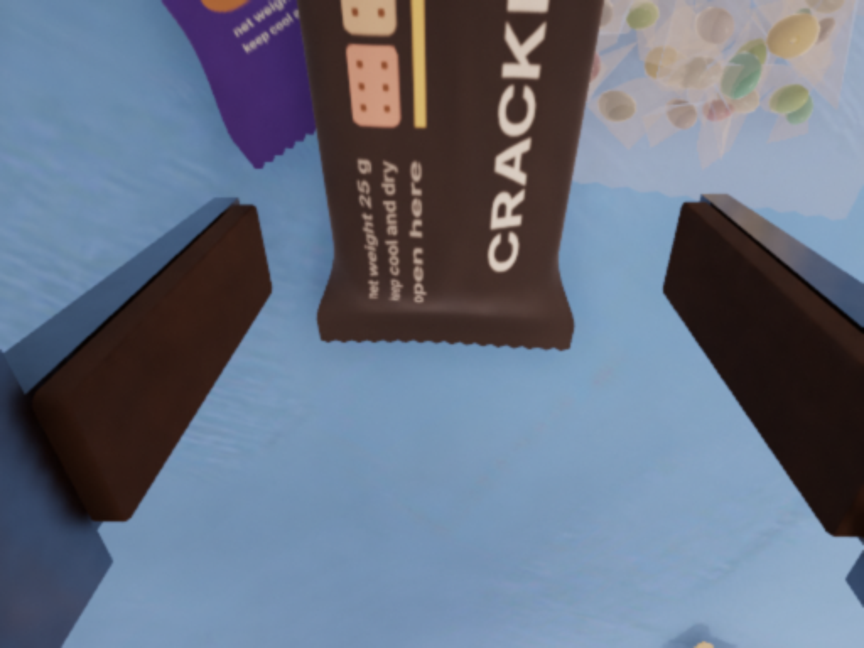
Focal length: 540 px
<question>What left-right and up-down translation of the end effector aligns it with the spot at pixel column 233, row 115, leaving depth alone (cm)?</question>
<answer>4.0 to the left, 1.6 up</answer>
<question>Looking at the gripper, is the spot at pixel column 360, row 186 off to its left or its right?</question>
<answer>left</answer>
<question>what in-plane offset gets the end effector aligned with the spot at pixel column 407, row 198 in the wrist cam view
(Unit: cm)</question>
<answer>0.9 to the left, 0.6 up</answer>
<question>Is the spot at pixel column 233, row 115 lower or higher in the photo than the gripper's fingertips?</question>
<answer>higher</answer>
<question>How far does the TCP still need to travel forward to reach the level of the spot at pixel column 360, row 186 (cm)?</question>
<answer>0.6</answer>
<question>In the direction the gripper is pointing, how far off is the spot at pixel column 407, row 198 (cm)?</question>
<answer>0.5</answer>
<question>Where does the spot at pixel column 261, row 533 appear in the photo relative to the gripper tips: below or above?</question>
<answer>below</answer>
